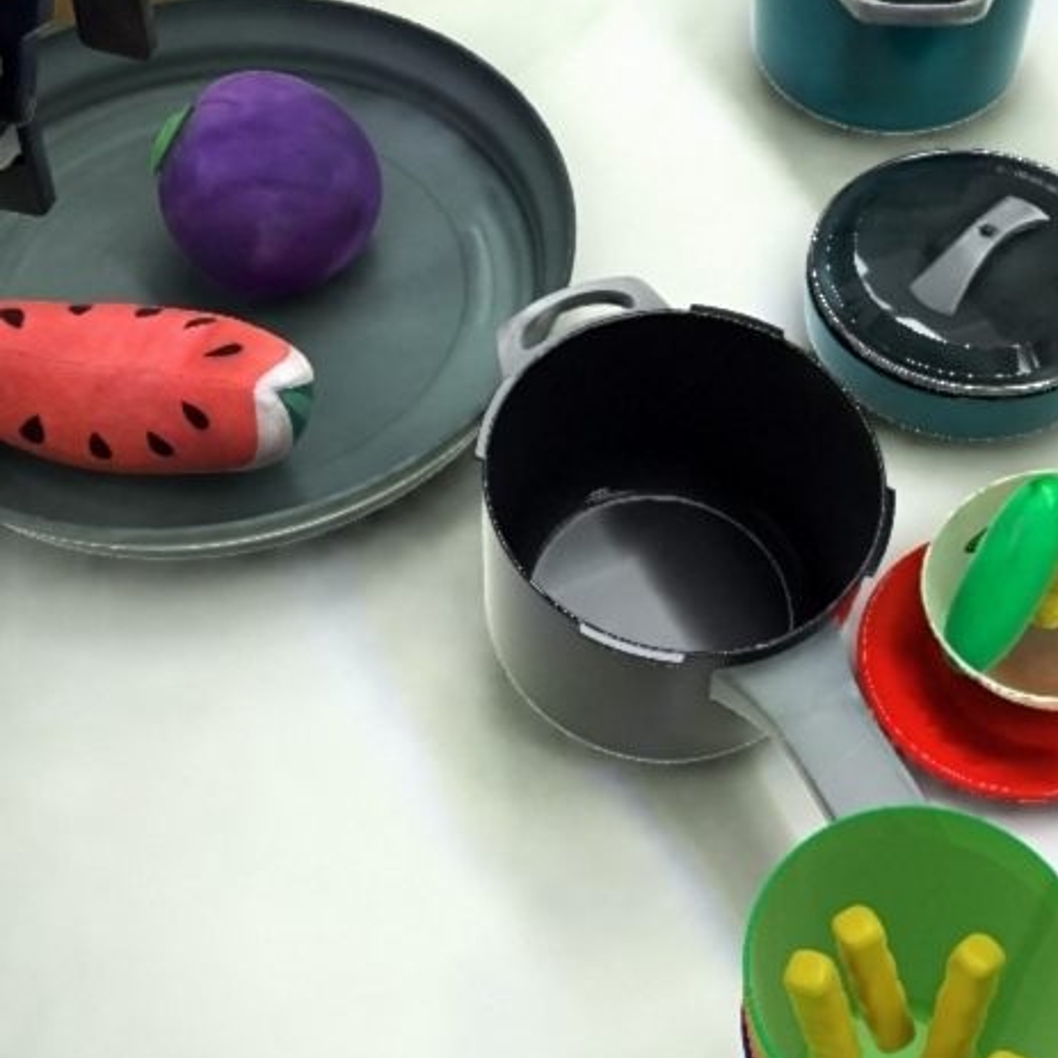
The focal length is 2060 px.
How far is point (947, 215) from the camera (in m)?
0.705
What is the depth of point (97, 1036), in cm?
55.3
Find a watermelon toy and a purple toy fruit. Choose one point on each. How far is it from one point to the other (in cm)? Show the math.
Watermelon toy: pixel (142, 414), depth ≈ 63.6 cm
Purple toy fruit: pixel (279, 154), depth ≈ 67.9 cm
Gap in the image plane ≈ 9.1 cm
Depth gap = 67.9 − 63.6 = 4.3 cm
Straight-line distance = √(gap in the image plane² + depth gap²) = √(9.1² + 4.3²) = 10.1 cm
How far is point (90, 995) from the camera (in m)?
0.560
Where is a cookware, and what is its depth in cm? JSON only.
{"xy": [1031, 300], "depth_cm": 68.2}
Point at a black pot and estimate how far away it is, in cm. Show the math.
Pixel: (730, 542)
Edge pixels: (663, 299), (712, 756)
Size in pixels = √((712 − 663)² + (756 − 299)²) = 460 px
True size ≈ 13.3 cm
Distance from the camera = focal length × true size / size in pixels = 2060 × 13.3 / 460 = 59.6 cm
